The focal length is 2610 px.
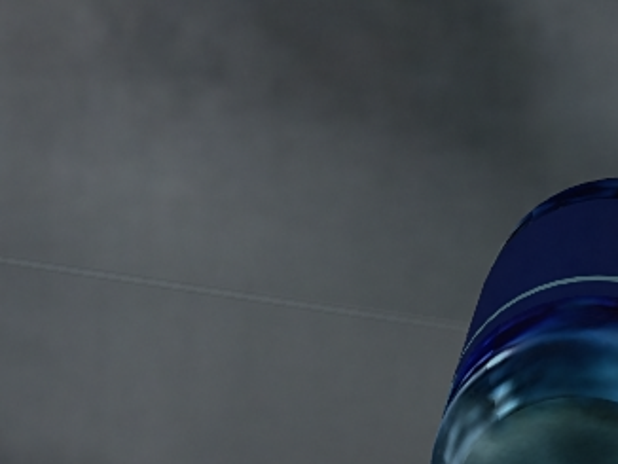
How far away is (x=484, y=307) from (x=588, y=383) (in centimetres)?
7.9

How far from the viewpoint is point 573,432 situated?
53.6cm

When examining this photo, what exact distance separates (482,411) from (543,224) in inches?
4.25

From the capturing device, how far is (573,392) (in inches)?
21.06

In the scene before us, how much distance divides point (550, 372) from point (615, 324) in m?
0.023

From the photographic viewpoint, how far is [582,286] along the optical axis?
1.904 ft

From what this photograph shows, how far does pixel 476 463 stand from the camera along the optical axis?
0.542 metres

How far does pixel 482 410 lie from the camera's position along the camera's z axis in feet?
1.790

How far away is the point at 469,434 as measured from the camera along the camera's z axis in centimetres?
54.5

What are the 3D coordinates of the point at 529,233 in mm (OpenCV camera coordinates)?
(54, 0, 643)

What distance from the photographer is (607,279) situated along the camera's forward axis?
1.918ft

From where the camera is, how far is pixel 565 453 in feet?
1.764

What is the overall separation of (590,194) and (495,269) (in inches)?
1.34

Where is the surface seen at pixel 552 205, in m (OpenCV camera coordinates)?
(0.062, -0.007, 0.660)

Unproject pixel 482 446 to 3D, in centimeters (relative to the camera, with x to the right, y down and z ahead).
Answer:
(3.6, 4.5, 54.1)

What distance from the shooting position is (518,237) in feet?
2.132

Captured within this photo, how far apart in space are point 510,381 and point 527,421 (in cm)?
1.1
